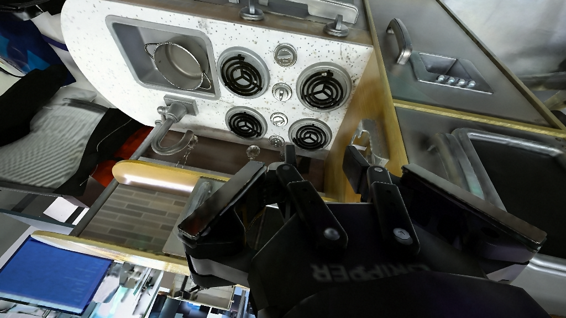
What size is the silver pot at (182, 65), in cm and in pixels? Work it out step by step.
Real span: about 13.5 cm
Edges: (159, 71), (207, 59)
Span in pixels = sqrt((207 - 159)^2 + (71 - 59)^2) = 49 px
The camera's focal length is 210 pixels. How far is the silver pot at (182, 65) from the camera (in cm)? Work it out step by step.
Distance = focal length * real span / span in pixels = 210 * 13.5 / 49 = 57.9 cm
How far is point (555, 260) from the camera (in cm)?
17.9
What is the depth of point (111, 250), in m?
0.362
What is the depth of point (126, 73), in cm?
58.7
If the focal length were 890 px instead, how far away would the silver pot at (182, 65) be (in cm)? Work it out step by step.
Distance = focal length * real span / span in pixels = 890 * 13.5 / 49 = 245.2 cm
